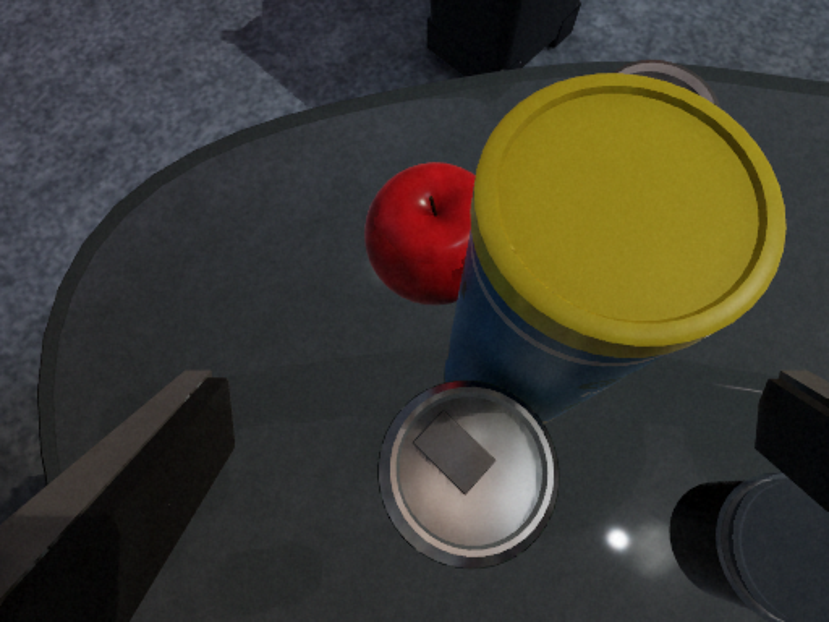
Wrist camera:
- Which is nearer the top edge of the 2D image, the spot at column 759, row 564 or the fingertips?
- the fingertips
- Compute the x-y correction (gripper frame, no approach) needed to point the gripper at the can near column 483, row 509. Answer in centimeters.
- right: 0.8 centimeters, down: 6.2 centimeters
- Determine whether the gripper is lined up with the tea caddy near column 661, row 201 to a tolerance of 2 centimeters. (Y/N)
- N
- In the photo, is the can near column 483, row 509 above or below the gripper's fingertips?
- below
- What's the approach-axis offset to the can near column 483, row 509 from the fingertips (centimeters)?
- 6.1 centimeters
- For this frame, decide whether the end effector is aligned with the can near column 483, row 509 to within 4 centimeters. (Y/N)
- N
